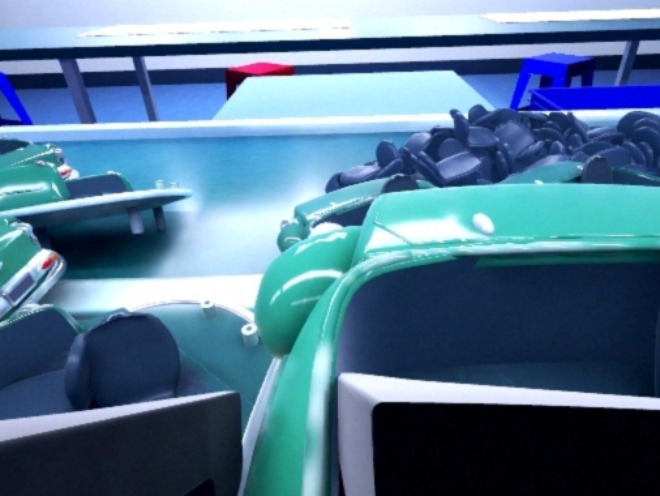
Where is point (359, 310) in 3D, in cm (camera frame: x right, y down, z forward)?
(0.5, 1.1, 7.7)

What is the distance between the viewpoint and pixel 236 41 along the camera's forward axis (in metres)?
1.55

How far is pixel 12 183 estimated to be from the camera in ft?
1.13

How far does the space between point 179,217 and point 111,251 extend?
7.9 cm

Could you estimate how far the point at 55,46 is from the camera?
1.59 m

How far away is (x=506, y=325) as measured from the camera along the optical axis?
0.09 metres

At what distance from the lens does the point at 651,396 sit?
0.09 meters

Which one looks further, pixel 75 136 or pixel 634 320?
pixel 75 136

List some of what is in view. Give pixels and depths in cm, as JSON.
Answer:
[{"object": "dark blue seat", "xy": [444, 167], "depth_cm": 43.6}, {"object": "green shell", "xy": [98, 197], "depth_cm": 34.1}]

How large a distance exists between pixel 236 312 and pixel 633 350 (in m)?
0.21

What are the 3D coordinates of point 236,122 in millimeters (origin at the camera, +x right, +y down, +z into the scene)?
(-150, -203, 722)

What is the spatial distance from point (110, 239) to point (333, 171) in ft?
0.89

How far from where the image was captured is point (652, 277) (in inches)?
3.24

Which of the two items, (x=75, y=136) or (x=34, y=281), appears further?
(x=75, y=136)

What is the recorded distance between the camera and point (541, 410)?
2.7 centimetres

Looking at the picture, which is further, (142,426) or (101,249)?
(101,249)

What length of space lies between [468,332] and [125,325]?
16.1 cm

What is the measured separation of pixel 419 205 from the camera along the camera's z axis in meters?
0.10
